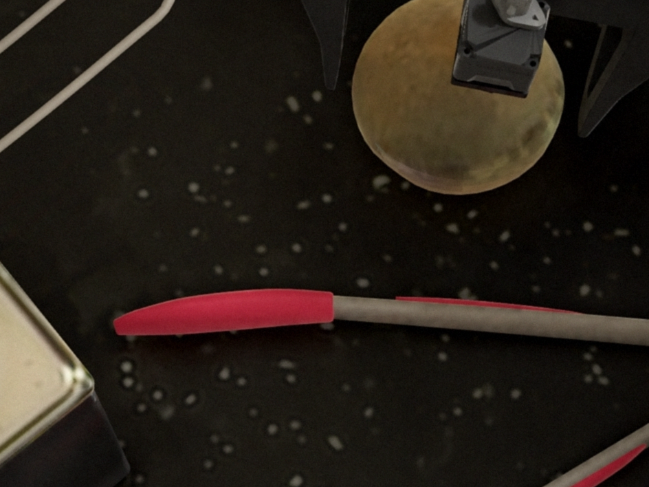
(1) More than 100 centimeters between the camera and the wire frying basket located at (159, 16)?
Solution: no
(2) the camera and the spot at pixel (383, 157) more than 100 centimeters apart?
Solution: no
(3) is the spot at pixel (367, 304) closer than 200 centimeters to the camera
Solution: yes
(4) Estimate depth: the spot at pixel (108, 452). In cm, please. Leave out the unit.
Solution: 73.2
